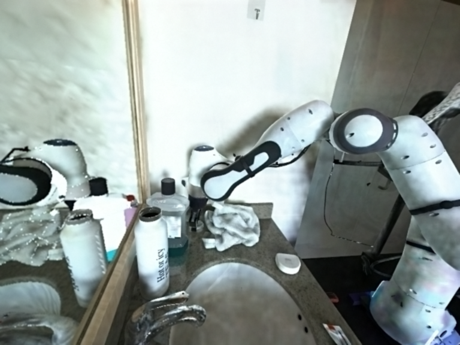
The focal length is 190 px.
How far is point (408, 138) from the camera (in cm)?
41.4
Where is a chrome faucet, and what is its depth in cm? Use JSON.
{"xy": [138, 322], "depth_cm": 36.0}
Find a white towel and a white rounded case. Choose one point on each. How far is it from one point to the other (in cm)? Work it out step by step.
White towel: pixel (224, 228), depth ≈ 69.0 cm
White rounded case: pixel (291, 260), depth ≈ 63.0 cm
Offset across the image ≈ 24.8 cm
Depth offset = 69.0 - 63.0 = 6.0 cm
Distance = √(offset across the image² + depth offset²) = √(24.8² + 6.0²) = 25.5 cm
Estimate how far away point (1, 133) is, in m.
0.16
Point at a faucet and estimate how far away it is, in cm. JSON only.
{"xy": [172, 317], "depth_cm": 39.0}
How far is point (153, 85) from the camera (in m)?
0.64
